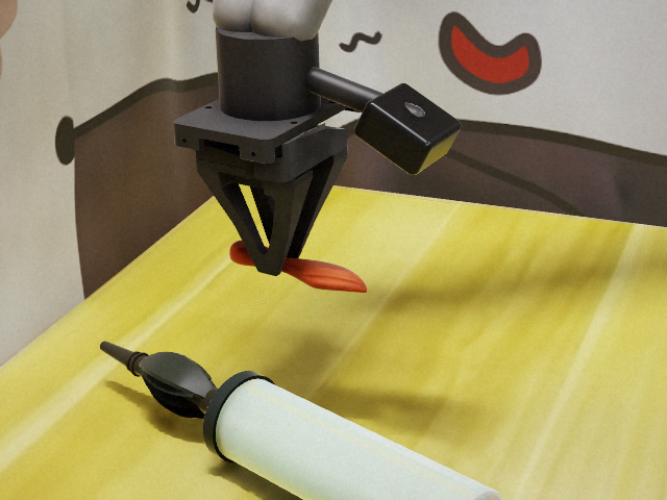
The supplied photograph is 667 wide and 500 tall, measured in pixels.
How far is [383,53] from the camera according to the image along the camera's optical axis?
3.369 ft

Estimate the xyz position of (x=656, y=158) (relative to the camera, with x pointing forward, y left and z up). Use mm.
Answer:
(1002, -268, 76)

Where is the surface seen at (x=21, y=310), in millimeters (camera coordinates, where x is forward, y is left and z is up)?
(817, 211, -41)

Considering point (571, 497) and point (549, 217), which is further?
point (549, 217)

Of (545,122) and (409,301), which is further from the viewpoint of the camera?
(545,122)

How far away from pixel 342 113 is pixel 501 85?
14.5 centimetres

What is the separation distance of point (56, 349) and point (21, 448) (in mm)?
121

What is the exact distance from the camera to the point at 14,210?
2.573ft

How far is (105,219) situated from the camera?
902 mm

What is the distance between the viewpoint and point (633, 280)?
89.2 cm

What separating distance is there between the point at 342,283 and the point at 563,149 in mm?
388

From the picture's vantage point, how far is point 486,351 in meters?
0.800

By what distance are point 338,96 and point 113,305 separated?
0.308m

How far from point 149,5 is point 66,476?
36.5cm

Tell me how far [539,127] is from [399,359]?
0.996 ft

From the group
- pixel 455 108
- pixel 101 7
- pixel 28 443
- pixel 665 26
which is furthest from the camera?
pixel 455 108

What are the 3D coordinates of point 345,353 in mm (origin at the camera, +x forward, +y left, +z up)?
(802, -8, -69)

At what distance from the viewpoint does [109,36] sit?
0.850 m

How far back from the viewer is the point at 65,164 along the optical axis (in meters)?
0.826

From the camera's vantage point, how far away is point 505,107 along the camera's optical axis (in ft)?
3.305

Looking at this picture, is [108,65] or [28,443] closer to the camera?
[28,443]

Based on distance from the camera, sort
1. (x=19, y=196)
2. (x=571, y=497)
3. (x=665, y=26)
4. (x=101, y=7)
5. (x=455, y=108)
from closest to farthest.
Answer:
(x=571, y=497), (x=19, y=196), (x=101, y=7), (x=665, y=26), (x=455, y=108)

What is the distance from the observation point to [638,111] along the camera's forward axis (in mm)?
987
